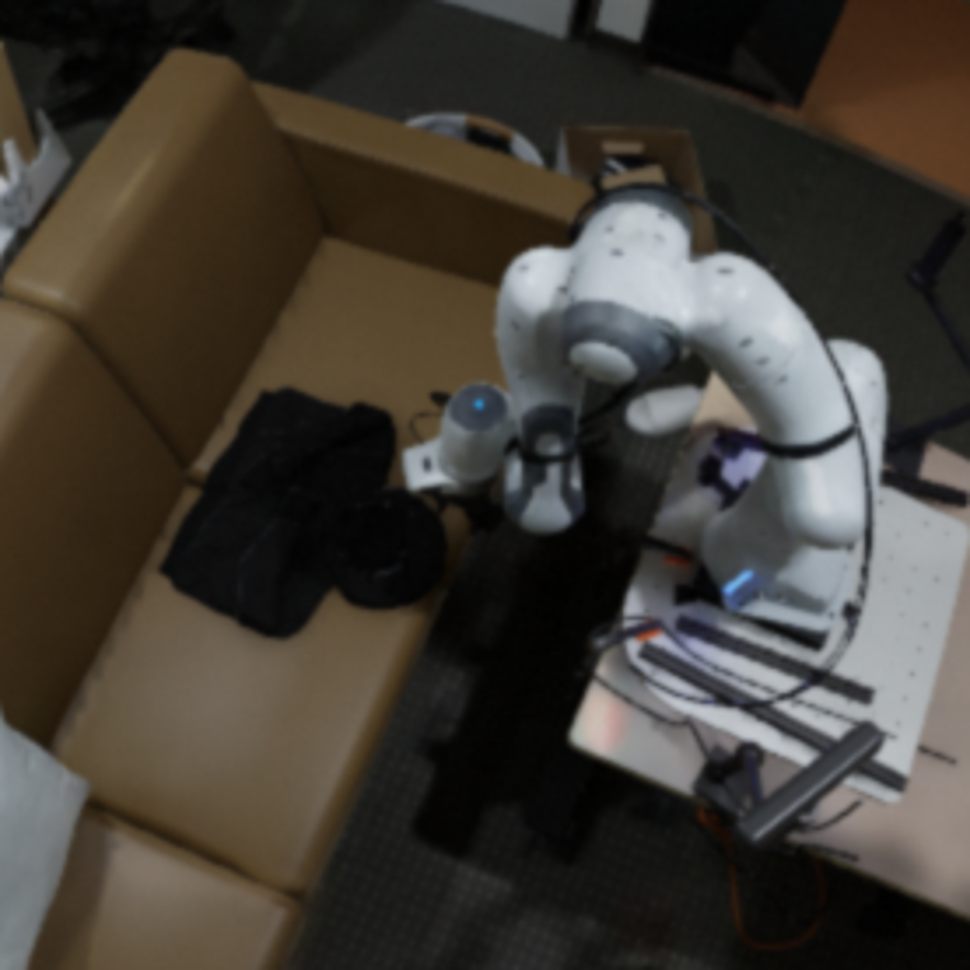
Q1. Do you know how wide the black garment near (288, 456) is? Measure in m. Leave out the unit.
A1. 0.45

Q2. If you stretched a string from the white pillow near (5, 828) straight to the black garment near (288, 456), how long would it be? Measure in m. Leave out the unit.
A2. 0.81

